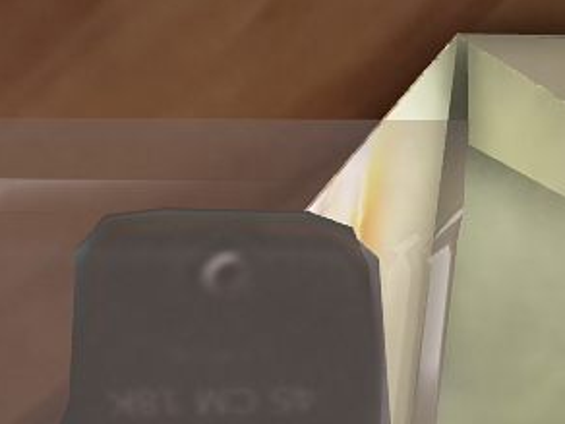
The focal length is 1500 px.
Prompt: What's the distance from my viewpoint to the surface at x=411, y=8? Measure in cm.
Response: ~29.5 cm

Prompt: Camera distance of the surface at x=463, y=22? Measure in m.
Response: ~0.297 m

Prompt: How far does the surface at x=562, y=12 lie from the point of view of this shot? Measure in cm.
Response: ~29.9 cm

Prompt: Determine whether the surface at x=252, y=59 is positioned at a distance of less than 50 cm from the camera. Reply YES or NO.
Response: YES

